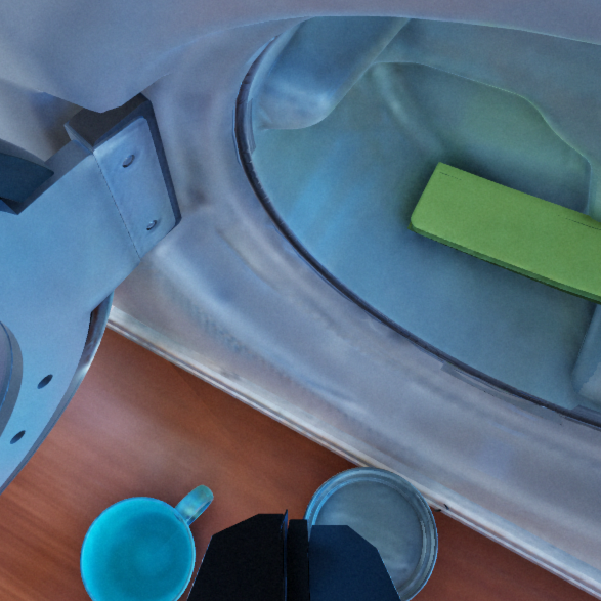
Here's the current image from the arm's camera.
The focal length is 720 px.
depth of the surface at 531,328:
33.2 cm
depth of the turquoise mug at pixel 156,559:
39.2 cm
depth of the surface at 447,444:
33.5 cm
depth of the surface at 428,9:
9.3 cm
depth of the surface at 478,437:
33.2 cm
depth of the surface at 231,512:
40.4 cm
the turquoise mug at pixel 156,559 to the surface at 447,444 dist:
17.4 cm
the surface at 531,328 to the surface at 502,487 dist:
7.3 cm
